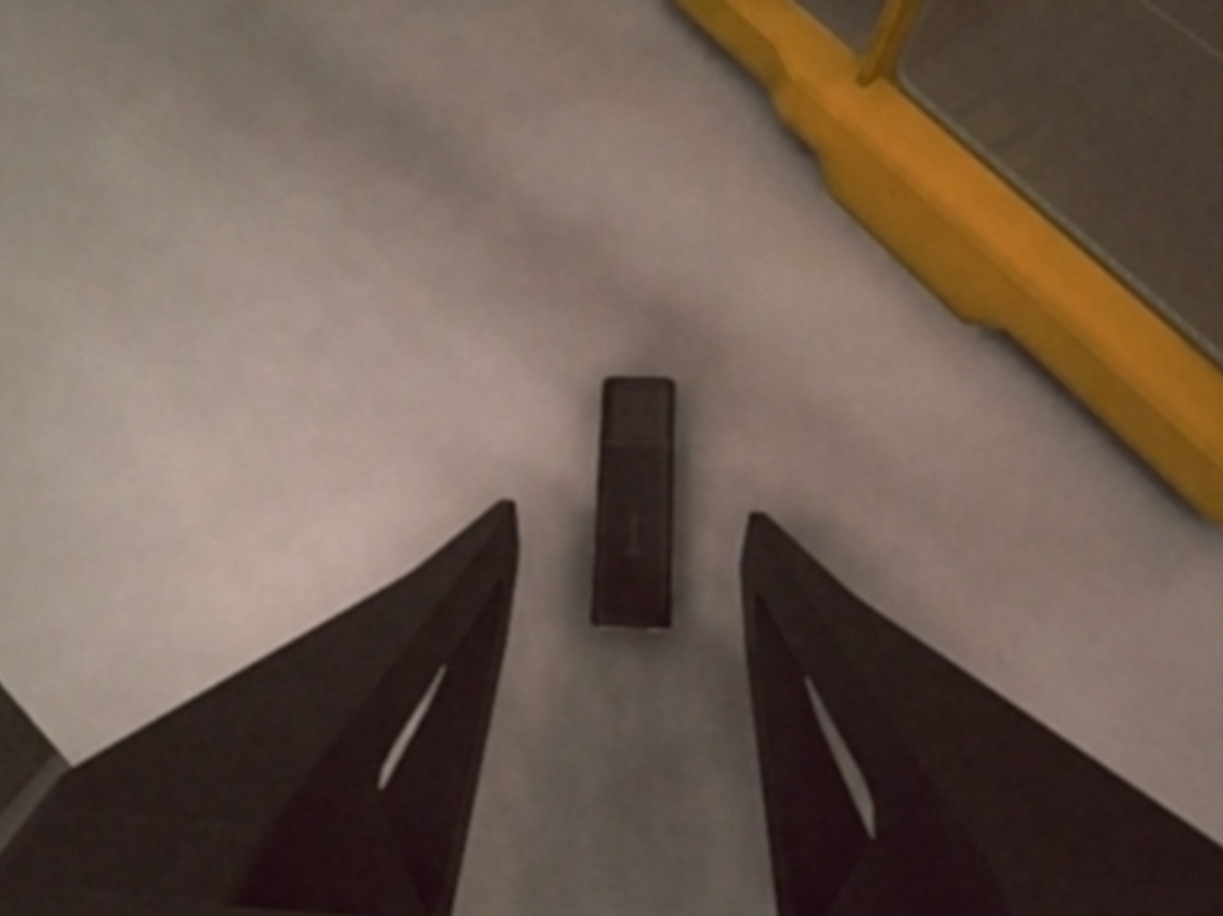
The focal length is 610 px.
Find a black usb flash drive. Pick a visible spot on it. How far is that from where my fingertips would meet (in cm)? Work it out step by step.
Where the fingertips would meet: at (630, 530), depth ≈ 11.8 cm
Black usb flash drive: at (632, 536), depth ≈ 13.5 cm
Ahead = object depth - fingertip depth = 13.5 - 11.8 = 1.7 cm
Right of the fingertips ≈ 0.1 cm
Down from the fingertips ≈ 0.3 cm
Total distance = √(ahead² + right² + down²) = √(1.7² + 0.1² + 0.3²) = 1.7 cm
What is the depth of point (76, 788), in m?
0.045
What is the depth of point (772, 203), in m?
0.169
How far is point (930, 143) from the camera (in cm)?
14.4
